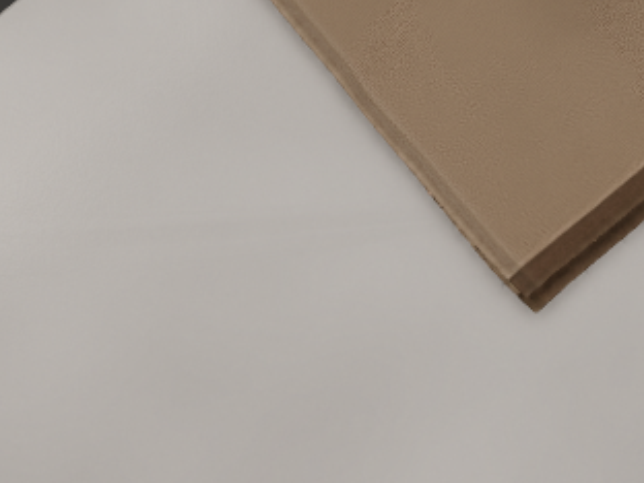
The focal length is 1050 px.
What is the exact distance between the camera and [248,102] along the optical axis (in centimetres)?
75.5

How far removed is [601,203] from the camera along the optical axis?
2.337 feet

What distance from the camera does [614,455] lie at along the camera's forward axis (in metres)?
0.725

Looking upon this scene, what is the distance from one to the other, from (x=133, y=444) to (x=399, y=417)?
192 mm

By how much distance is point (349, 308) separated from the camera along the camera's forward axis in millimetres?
749

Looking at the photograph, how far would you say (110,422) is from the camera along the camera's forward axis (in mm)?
778

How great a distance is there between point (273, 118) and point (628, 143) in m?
0.252

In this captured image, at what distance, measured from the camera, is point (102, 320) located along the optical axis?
2.547 feet

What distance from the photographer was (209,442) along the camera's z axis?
767 millimetres

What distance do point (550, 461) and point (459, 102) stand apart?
259 millimetres

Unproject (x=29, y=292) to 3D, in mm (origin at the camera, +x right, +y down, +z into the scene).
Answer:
(-210, 35, 784)

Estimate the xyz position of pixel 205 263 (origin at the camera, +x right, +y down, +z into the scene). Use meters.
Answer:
(-0.082, 0.015, 0.764)

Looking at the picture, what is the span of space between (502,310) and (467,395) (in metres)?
0.064

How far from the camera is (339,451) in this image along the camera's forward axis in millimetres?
754

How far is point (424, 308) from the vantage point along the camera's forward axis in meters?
0.741

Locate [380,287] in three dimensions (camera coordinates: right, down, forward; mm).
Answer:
(43, 33, 745)
